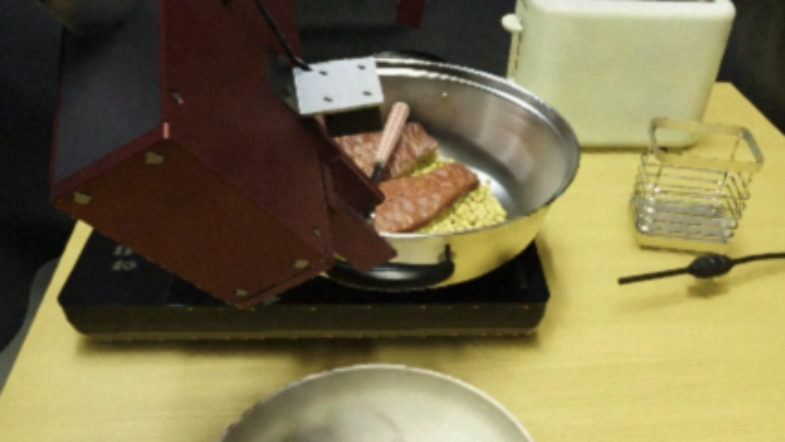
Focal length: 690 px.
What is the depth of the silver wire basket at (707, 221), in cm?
64.8
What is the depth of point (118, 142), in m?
0.197
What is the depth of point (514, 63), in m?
0.800
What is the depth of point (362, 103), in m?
0.283
